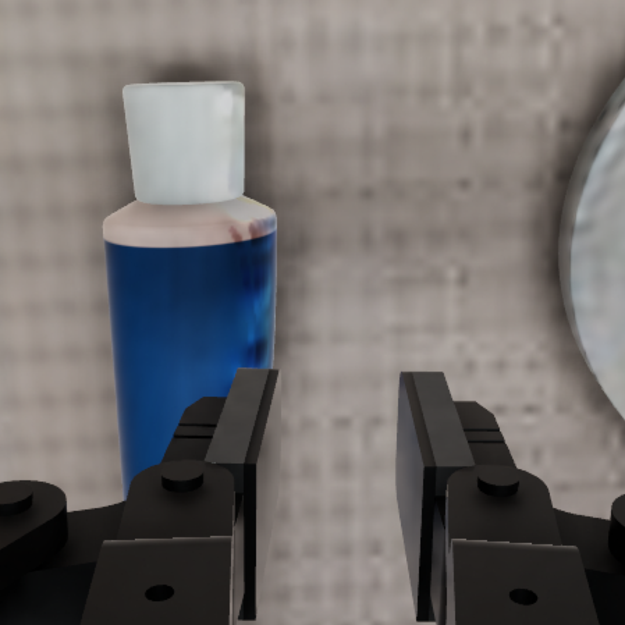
400 mm — is the spot at (558, 61) closer than that to the camera? Write 1 for yes and 0 for no.
1
280 mm — is the spot at (216, 174) closer than that to the camera? Write 1 for yes and 0 for no.
1
400 mm — is the spot at (329, 114) closer than that to the camera? Write 1 for yes and 0 for no.
1
400 mm — is the spot at (256, 78) closer than that to the camera? Write 1 for yes and 0 for no.
1
410 mm — is the spot at (84, 487) closer than that to the camera? Write 1 for yes and 0 for no.
1
100 mm — is the spot at (123, 110) closer than that to the camera? Write 1 for yes and 0 for no.
0
